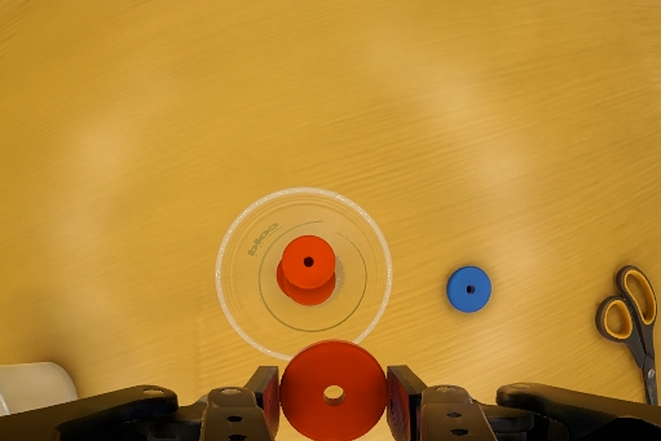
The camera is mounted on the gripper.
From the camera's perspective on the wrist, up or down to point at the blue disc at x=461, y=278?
Up.
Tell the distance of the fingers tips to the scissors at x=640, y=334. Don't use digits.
Fourteen inches.
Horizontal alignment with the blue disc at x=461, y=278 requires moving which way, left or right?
Right.
